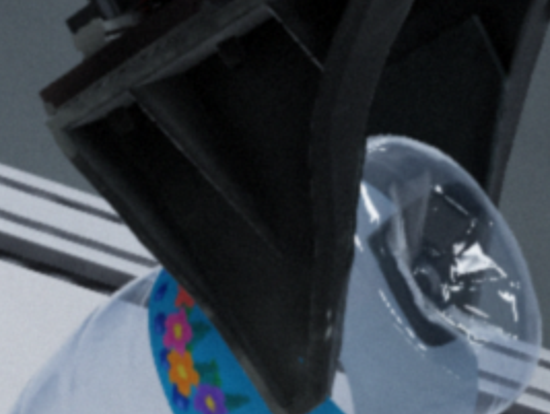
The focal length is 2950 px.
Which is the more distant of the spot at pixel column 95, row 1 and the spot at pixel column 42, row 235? The spot at pixel column 42, row 235
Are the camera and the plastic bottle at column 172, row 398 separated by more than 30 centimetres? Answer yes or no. Yes
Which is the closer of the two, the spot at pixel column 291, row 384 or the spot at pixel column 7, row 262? The spot at pixel column 291, row 384
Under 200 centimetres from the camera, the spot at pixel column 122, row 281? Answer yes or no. Yes
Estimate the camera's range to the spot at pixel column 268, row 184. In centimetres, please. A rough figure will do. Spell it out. Sixty-one centimetres
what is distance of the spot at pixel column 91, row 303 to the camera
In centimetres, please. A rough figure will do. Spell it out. One hundred thirty-four centimetres
